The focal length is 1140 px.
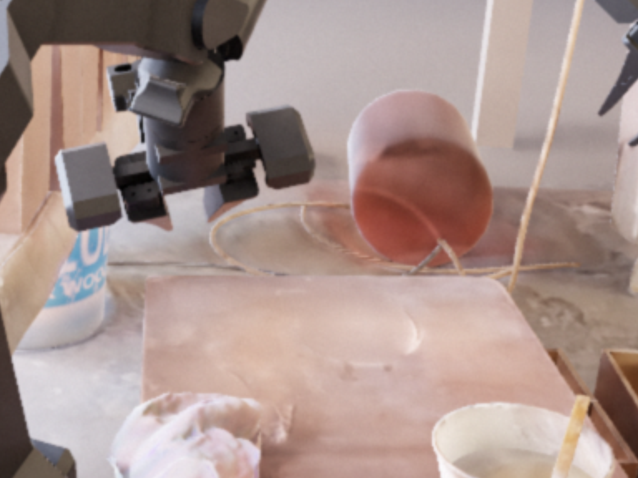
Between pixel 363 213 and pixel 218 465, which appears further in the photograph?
pixel 363 213

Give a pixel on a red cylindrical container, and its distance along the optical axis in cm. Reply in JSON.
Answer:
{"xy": [449, 183], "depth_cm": 212.4}

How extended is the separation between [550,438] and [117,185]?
391 millimetres

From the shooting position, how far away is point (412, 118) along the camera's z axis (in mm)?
2271

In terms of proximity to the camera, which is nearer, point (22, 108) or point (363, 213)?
point (22, 108)

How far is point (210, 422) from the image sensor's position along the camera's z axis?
85.8cm

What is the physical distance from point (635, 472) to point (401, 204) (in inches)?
35.74

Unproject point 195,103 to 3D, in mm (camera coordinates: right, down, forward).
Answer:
(-80, -88, 735)

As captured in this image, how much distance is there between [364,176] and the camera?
85.05 inches

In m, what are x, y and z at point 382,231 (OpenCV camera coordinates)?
(0.120, -0.014, 2.162)

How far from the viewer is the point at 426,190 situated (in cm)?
212.7

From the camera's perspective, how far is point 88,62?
135.5 centimetres

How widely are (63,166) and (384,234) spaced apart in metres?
1.380

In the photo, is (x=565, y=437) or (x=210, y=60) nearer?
(x=210, y=60)

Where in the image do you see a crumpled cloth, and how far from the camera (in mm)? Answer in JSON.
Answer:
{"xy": [198, 472], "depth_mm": 782}

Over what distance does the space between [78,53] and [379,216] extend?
969 mm

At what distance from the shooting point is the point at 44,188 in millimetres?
1213

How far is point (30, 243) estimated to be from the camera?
1.122 meters

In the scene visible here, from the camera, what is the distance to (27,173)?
1118 millimetres
